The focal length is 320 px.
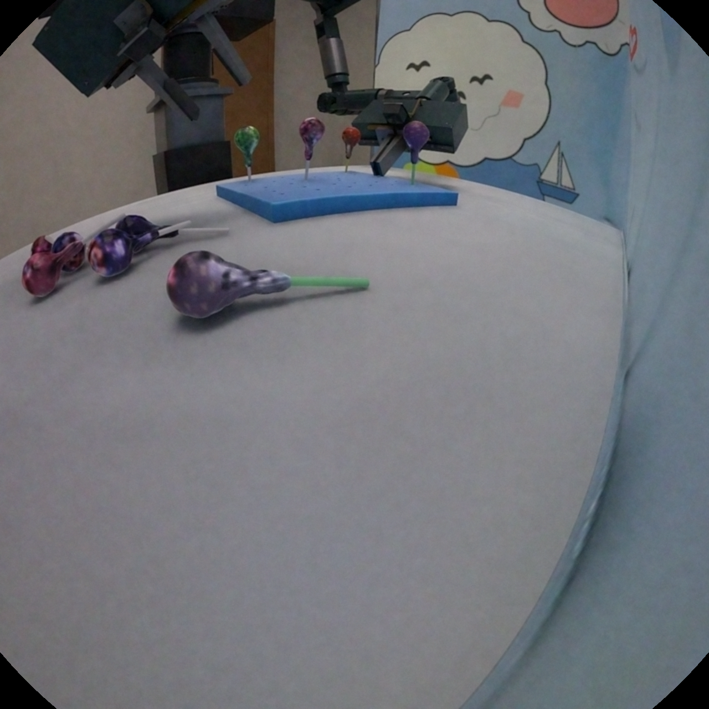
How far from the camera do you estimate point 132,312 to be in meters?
0.109

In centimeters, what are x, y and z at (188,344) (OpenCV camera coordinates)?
(-5.3, -0.3, 9.2)

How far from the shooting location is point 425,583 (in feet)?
0.139

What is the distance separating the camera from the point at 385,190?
253 millimetres

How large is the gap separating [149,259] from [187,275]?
4.16 inches

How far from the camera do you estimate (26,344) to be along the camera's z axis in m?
0.089

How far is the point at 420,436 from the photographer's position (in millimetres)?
68

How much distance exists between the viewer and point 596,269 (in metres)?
0.179

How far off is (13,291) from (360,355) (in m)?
0.276

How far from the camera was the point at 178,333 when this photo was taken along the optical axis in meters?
0.097

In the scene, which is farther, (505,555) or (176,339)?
(176,339)

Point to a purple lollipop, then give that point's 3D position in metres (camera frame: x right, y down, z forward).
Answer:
(121,247), at (-0.124, -0.057, 0.131)

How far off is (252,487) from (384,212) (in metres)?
0.237

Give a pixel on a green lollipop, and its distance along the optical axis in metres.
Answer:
(246, 142), 0.282 metres

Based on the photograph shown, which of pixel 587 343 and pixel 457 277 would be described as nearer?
pixel 587 343

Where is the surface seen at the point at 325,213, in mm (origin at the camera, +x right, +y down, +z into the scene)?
(-22, -106, 224)

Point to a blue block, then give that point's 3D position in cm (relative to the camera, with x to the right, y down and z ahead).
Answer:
(280, 207), at (-5.1, -10.2, 20.2)

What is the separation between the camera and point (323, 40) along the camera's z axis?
20.98 inches

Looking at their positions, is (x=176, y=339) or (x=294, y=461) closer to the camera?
(x=294, y=461)

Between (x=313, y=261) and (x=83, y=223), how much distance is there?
433 millimetres
